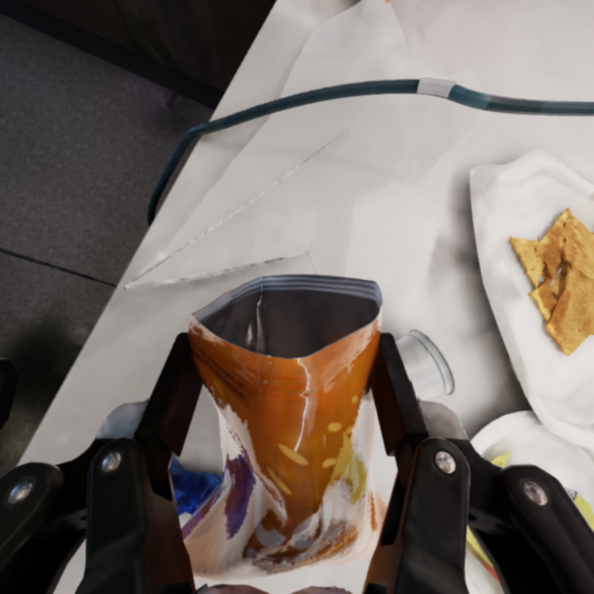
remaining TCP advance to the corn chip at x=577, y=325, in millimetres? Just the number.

73

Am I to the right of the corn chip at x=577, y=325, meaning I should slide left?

Nope

